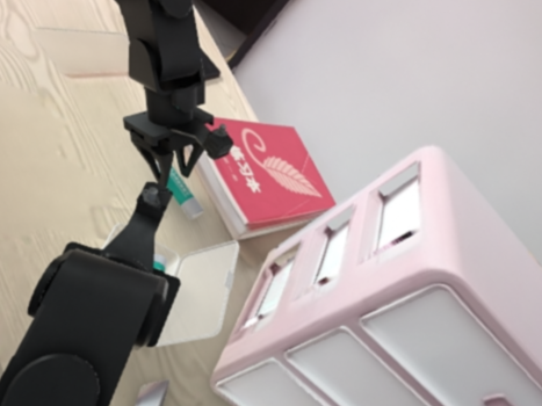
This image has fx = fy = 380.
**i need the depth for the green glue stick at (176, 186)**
~56.5 cm

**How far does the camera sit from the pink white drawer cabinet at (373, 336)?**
~31.7 cm

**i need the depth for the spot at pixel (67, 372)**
~20.2 cm

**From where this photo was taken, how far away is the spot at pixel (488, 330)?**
~27.6 cm

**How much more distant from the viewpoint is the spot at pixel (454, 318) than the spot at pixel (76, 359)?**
~8.6 cm

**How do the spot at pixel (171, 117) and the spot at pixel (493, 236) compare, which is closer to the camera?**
the spot at pixel (493, 236)

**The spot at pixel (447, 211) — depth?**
~33.6 cm

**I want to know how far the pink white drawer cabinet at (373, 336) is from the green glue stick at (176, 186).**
~36.3 cm

